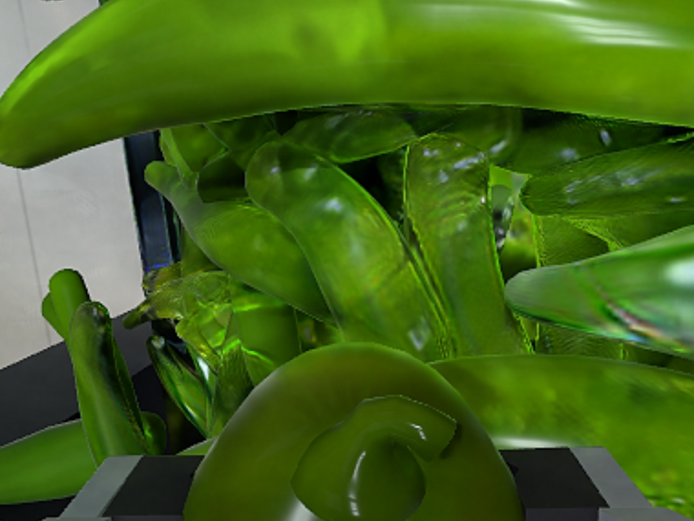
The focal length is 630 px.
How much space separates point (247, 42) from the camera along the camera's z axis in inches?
5.36

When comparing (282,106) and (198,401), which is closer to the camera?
(282,106)

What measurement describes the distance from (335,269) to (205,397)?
17.0 cm

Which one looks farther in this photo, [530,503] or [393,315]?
[393,315]

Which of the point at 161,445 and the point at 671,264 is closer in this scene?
the point at 671,264

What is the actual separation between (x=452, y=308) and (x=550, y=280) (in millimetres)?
38

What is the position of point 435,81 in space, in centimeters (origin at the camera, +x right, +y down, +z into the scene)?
(1.9, -3.9, 13.5)

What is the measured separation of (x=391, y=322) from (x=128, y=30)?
96 millimetres

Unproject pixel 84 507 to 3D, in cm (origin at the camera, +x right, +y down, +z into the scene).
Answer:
(-3.1, 2.9, 7.4)

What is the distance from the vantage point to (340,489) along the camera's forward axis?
0.204 feet

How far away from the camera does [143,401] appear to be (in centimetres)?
46.7

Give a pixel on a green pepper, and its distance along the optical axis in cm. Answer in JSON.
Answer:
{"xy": [660, 291], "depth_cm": 14.5}

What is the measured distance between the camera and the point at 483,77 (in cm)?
13.2

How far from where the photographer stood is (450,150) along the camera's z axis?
195 millimetres

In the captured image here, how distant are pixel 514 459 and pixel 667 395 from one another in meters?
0.075

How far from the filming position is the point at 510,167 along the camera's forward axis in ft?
0.673

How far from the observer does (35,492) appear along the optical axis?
0.313 meters

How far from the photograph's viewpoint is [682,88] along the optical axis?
0.121 meters
